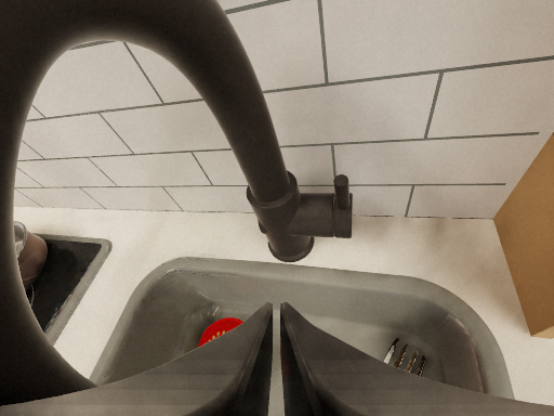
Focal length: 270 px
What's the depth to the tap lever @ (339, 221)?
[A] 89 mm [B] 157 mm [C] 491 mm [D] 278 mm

B

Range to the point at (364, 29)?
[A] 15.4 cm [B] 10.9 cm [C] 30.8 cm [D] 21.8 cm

B

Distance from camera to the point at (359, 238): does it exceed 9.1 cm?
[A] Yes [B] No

A

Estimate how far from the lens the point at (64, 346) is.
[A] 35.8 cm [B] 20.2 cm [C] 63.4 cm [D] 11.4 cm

B

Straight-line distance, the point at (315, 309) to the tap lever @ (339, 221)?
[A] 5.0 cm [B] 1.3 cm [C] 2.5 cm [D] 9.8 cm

D

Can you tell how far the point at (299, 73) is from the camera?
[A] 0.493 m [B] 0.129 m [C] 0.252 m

B

